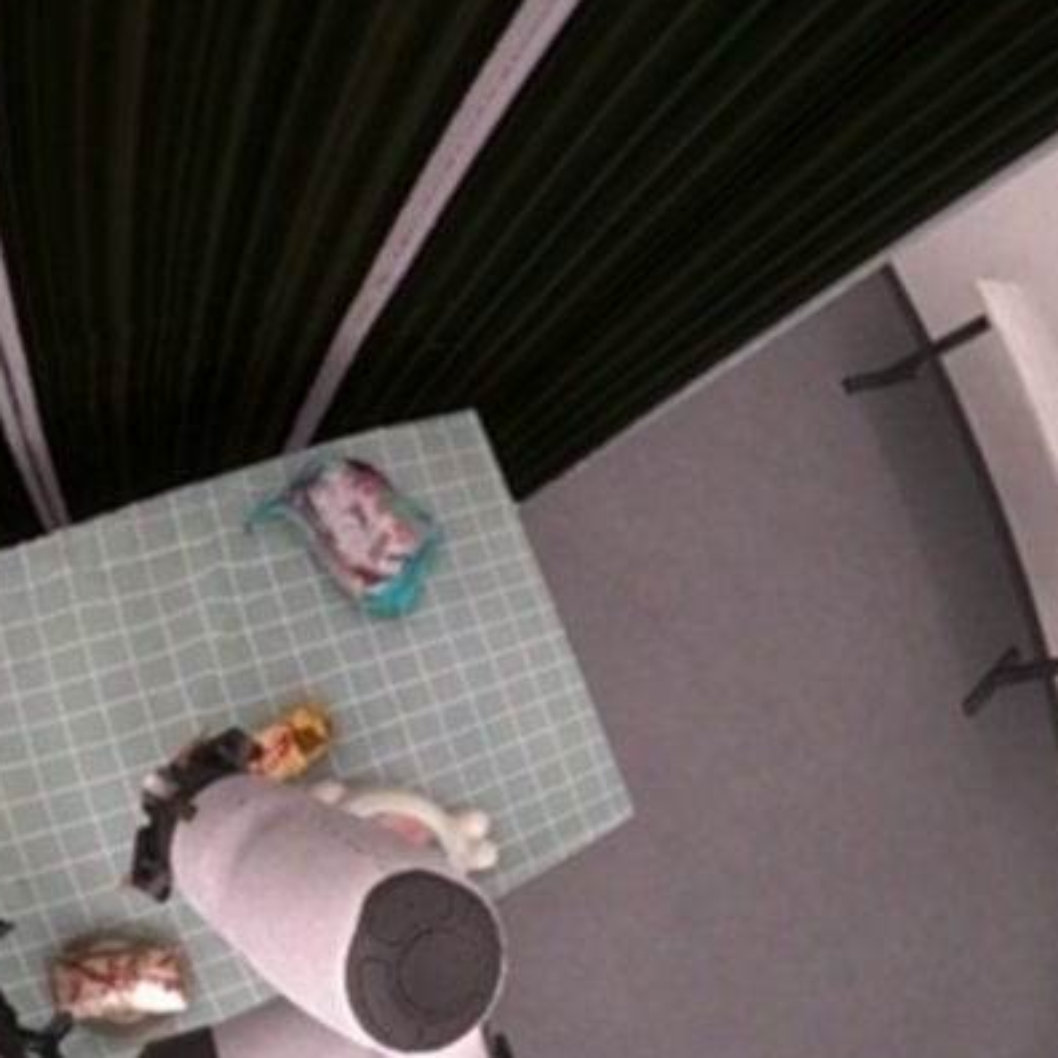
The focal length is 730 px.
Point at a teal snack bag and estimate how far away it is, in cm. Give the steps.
Location: (383, 575)
Opposite edges: (282, 486), (424, 568)
Size in pixels = sqrt((424 - 282)^2 + (568 - 486)^2) = 164 px
Physical size ≈ 20.1 cm
Distance = focal length * physical size / size in pixels = 730 * 20.1 / 164 = 89.5 cm
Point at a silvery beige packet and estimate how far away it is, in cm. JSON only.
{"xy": [97, 976], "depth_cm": 60.9}
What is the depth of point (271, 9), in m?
0.410
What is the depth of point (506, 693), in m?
0.933
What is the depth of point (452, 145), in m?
0.675
